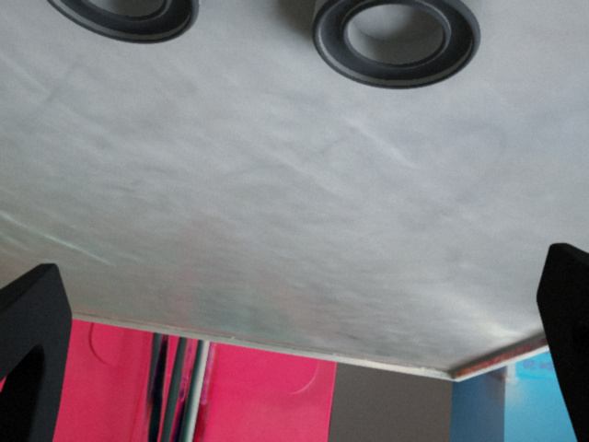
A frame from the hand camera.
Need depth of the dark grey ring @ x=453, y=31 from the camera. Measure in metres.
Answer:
0.284 metres
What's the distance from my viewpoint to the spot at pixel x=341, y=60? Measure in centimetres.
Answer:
31.3 centimetres
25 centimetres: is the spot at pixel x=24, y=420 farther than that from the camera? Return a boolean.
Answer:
false
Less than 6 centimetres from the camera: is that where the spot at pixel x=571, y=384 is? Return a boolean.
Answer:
false
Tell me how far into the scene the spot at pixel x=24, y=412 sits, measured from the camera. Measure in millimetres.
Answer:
105 millimetres
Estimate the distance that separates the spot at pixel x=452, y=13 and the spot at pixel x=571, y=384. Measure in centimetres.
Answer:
19.9 centimetres
